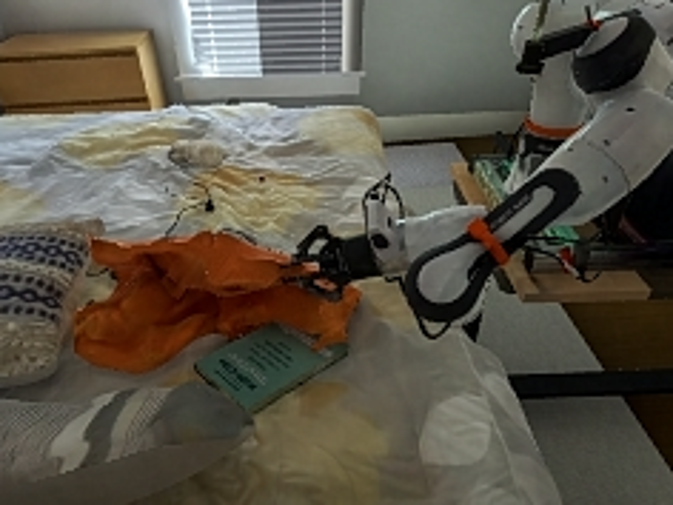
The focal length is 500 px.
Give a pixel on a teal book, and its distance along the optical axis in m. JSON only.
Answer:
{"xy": [240, 375], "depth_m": 0.839}

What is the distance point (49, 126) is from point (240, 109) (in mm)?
718

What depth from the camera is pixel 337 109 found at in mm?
2006

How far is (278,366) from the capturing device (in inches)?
33.86

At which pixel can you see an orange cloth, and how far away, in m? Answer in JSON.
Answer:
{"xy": [146, 335], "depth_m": 0.906}

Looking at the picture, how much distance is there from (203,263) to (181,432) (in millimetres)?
425

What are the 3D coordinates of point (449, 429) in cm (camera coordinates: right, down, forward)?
(16.8, 27.2, 74.3)

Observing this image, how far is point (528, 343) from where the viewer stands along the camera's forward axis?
1.890 m

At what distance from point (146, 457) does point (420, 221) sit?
1.677 feet

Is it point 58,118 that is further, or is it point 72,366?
point 58,118

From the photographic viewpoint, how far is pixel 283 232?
4.186 feet

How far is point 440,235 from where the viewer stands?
2.488 feet

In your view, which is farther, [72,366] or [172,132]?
[172,132]

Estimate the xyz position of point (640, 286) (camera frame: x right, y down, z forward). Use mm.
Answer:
(592, 78, 1031)

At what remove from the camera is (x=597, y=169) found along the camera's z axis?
0.695 metres

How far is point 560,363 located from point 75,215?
165.4 cm

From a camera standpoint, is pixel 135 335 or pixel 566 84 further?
pixel 566 84

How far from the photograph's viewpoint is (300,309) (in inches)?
36.71

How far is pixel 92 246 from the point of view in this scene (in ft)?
2.743
